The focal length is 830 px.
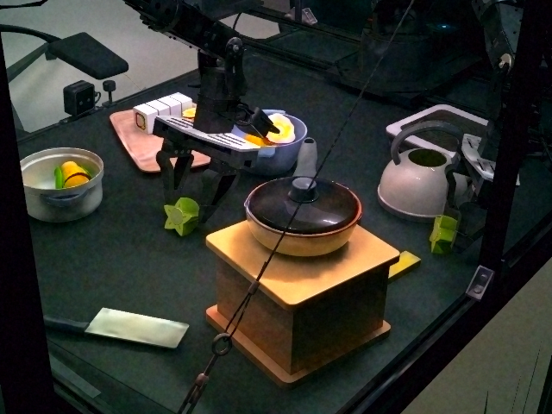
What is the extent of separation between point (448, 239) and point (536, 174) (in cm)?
28.7

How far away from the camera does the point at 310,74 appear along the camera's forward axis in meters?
1.568

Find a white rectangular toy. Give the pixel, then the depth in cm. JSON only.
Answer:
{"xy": [143, 114], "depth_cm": 131.0}

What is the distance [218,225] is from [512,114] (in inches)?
16.59

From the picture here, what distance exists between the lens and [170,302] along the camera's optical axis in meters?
0.964

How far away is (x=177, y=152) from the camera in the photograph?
1.079 meters

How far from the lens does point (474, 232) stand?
3.277 ft

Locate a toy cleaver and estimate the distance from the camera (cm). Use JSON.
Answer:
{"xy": [160, 329], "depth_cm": 91.4}

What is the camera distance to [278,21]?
181.1 cm

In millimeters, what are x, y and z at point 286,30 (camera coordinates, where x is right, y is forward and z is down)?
(23, 1766, -375)

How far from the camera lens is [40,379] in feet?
1.422

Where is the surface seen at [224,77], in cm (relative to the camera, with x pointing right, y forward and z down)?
(-6.4, 103.2, -16.1)

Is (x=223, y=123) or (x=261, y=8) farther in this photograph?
(x=261, y=8)

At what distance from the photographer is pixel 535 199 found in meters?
1.185

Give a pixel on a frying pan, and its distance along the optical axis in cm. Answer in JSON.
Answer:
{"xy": [316, 246], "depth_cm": 82.9}

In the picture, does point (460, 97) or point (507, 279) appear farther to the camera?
point (460, 97)

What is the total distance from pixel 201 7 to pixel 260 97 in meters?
0.387

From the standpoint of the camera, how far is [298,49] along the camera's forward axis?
1.679 m

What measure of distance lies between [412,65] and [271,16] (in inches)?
19.10

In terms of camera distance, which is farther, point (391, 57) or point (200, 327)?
point (391, 57)

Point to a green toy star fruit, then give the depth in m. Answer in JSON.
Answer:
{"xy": [186, 212], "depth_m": 1.071}
